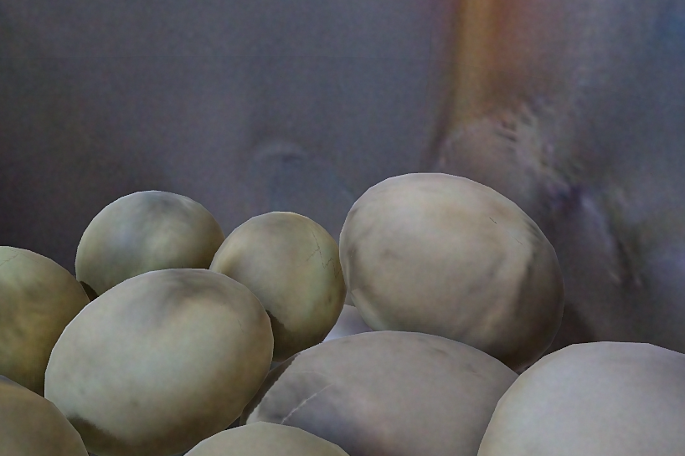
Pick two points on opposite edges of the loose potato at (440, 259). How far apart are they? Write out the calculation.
Real size ≈ 4.2 cm
Edge pixels: (341, 231), (565, 296)
Size in pixels = √((565 - 341)² + (296 - 231)²) = 233 px
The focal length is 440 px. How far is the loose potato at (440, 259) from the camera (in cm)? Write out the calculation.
Depth = focal length × real size / size in pixels = 440 × 4.2 / 233 = 7.9 cm
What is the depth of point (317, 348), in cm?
7.6
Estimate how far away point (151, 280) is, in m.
0.070
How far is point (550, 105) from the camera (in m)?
0.096
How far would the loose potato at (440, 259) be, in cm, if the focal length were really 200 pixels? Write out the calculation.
Depth = focal length × real size / size in pixels = 200 × 4.2 / 233 = 3.6 cm
